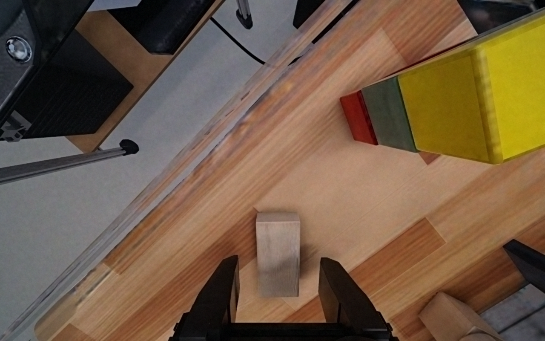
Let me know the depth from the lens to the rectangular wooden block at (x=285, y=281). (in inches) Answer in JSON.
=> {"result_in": 5.6}
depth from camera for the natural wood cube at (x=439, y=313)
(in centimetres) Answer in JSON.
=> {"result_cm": 15.4}
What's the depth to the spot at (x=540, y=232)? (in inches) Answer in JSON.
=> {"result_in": 5.9}
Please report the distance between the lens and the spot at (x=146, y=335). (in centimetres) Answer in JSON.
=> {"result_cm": 17.2}
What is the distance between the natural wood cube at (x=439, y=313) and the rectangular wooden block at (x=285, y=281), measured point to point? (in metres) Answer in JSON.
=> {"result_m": 0.123}
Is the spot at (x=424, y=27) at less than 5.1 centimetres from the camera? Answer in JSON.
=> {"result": false}
